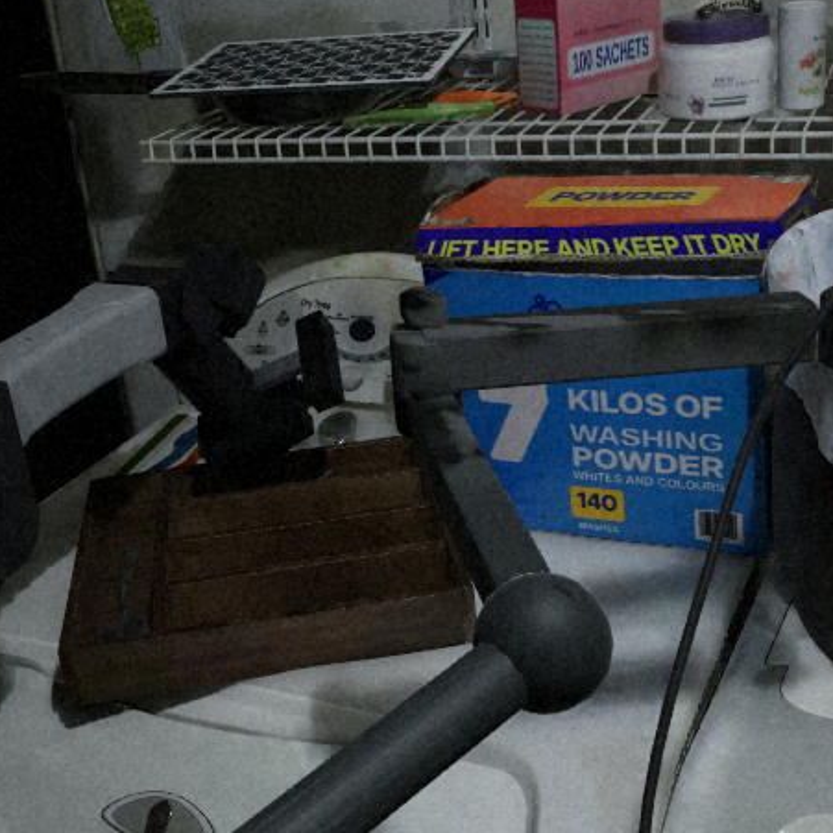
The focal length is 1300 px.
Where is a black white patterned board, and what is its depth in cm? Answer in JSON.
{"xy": [283, 72], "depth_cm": 134.5}
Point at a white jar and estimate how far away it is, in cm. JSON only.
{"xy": [693, 87], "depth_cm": 118.6}
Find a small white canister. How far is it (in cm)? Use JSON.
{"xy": [795, 89], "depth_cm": 119.2}
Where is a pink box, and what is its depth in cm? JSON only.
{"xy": [597, 17], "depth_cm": 127.3}
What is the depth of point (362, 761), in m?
0.398
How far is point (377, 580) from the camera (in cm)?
104.4
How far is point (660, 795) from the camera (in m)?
0.846
